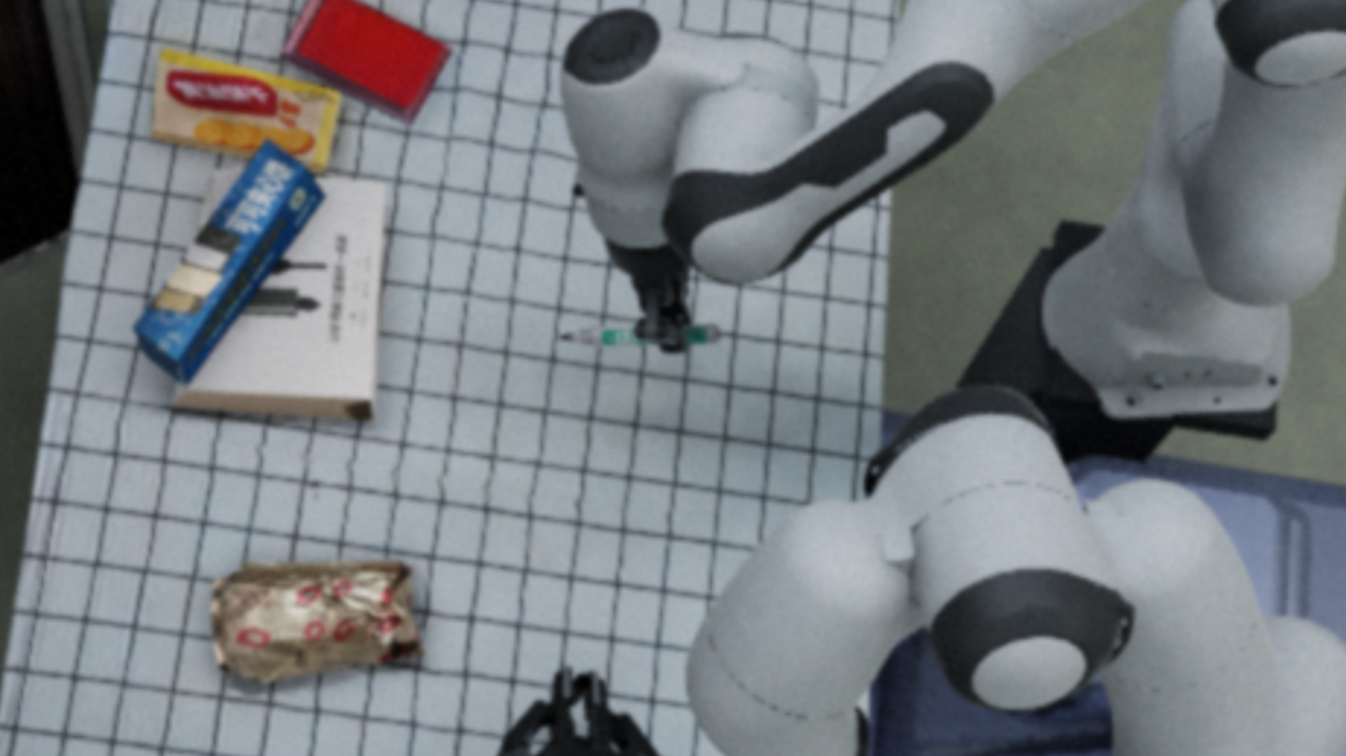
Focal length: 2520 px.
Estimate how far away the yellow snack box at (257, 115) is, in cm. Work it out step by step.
Actual size ≈ 15.4 cm
Endpoints: (155, 92), (332, 132)
Apparent size = √((332 - 155)² + (132 - 92)²) = 181 px
Depth = focal length × actual size / apparent size = 2520 × 15.4 / 181 = 214.4 cm
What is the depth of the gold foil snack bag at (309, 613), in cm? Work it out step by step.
Actual size ≈ 16.1 cm
Endpoints: (211, 627), (411, 600)
Apparent size = √((411 - 211)² + (627 - 600)²) = 202 px
Depth = focal length × actual size / apparent size = 2520 × 16.1 / 202 = 200.9 cm
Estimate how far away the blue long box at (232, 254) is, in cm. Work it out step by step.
Actual size ≈ 20.8 cm
Endpoints: (155, 361), (300, 161)
Apparent size = √((300 - 155)² + (361 - 161)²) = 247 px
Depth = focal length × actual size / apparent size = 2520 × 20.8 / 247 = 212.2 cm
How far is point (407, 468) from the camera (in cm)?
210.9
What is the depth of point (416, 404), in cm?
213.0
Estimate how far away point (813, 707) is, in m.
1.55
